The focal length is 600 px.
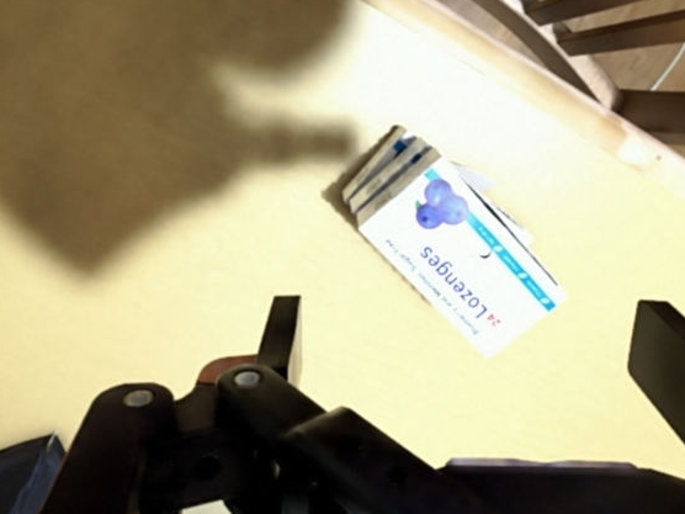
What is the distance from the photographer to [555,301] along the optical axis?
371 millimetres

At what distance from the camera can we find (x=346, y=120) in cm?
41.4

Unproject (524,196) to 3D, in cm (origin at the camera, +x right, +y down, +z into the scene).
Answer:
(13.4, -4.6, 43.9)

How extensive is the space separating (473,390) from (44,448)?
350 millimetres

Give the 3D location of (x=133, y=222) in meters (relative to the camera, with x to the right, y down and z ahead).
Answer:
(-0.154, -0.027, 0.440)

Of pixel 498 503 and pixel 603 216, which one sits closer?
pixel 498 503

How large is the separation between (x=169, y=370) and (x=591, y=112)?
377 mm

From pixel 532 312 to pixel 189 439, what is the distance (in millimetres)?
303

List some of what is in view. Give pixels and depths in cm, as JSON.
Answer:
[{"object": "small white box", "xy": [433, 202], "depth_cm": 34.4}]

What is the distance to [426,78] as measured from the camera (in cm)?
40.4

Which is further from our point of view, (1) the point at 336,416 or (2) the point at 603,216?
(2) the point at 603,216

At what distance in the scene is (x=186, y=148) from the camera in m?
0.420

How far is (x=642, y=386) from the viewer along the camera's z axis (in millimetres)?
153

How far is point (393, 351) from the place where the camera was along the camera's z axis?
1.600 ft

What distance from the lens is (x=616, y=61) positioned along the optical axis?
45.26 inches

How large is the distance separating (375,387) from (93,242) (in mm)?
249

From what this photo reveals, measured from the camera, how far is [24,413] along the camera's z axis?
50.3cm
